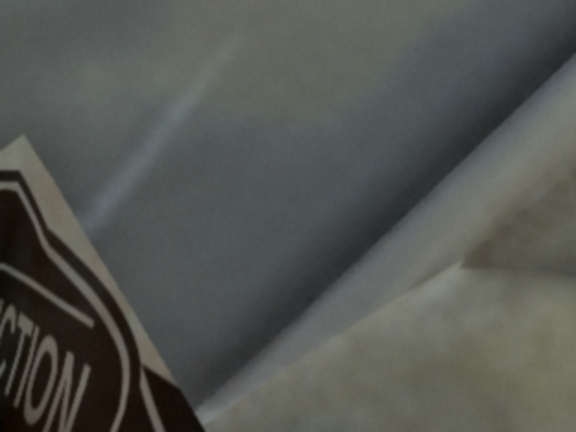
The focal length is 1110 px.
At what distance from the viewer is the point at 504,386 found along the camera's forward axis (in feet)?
0.321

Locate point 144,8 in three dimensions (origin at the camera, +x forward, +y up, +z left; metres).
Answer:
(0.137, 0.026, 0.018)

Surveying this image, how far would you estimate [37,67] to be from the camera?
13.7cm

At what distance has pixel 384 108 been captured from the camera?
152 mm

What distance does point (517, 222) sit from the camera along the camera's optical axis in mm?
109

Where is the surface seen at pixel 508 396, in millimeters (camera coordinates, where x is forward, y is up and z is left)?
(97, -16, -19)

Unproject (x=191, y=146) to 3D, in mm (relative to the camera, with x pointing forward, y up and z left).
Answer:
(147, 9, 13)

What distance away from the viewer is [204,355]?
161mm

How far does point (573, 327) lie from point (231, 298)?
0.220 ft

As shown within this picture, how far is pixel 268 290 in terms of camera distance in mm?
160

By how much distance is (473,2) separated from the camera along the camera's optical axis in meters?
0.149

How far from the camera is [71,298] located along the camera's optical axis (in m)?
0.085

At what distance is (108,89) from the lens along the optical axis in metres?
0.140
